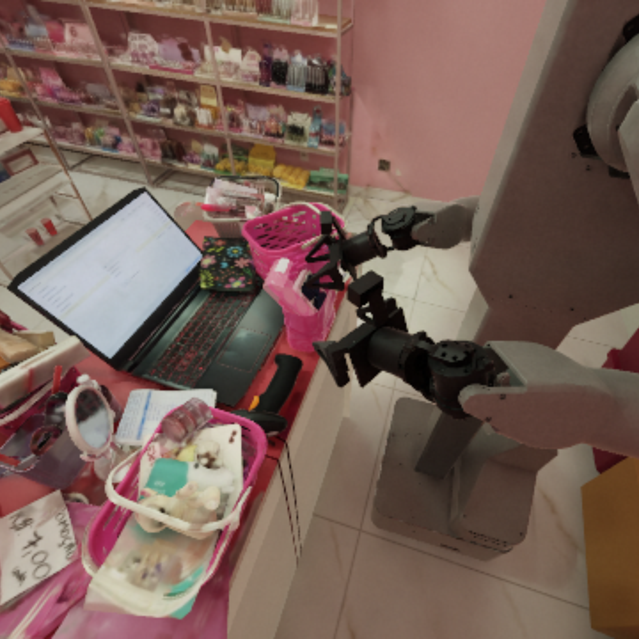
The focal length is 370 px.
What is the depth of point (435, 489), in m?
1.382
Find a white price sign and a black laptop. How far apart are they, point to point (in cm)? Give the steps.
White price sign: at (22, 565), depth ≈ 52.9 cm
Black laptop: at (134, 238), depth ≈ 81.4 cm
Offset across the image ≈ 53.2 cm
Depth offset = 81.4 - 52.9 = 28.5 cm
Distance = sqrt(offset across the image^2 + depth offset^2) = sqrt(53.2^2 + 28.5^2) = 60.4 cm
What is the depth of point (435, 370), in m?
0.385
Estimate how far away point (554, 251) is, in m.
0.579
